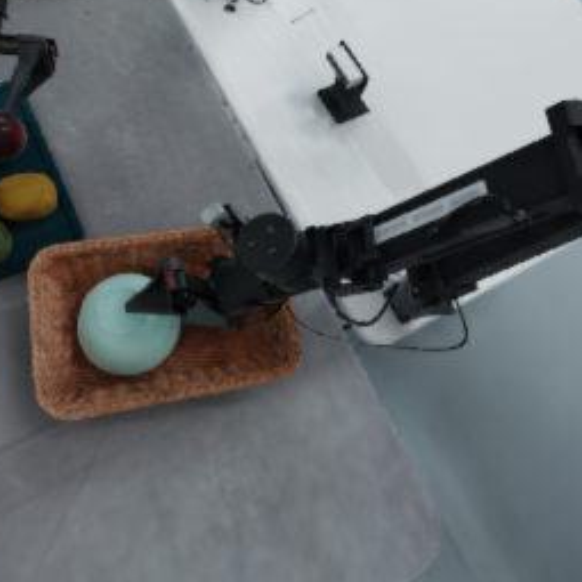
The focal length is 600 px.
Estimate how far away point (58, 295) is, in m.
0.701
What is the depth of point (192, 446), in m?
0.695
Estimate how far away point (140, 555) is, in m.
0.640
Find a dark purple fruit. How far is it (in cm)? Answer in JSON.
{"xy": [3, 140], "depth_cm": 73.2}
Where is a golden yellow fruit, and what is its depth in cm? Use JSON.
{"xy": [7, 197], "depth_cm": 71.1}
